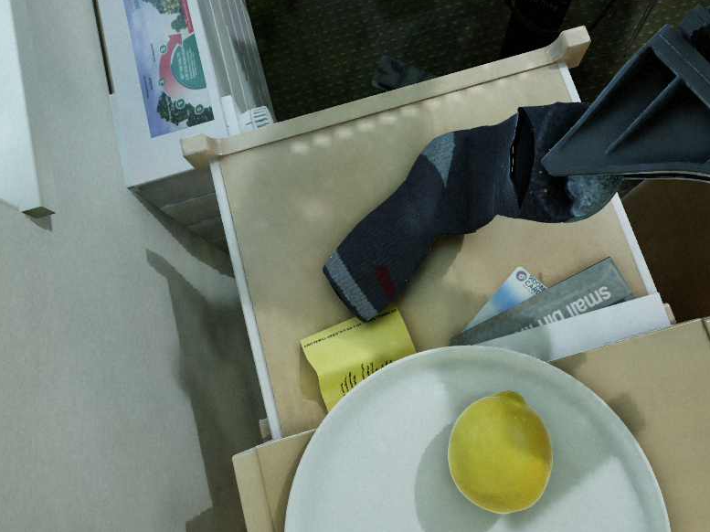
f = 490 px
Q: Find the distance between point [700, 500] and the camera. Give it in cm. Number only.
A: 32.9
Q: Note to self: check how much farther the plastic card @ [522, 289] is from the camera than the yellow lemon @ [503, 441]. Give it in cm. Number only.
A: 12.1
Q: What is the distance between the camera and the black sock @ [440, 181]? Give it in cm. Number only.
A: 42.2
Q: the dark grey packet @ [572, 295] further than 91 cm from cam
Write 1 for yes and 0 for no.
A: 0
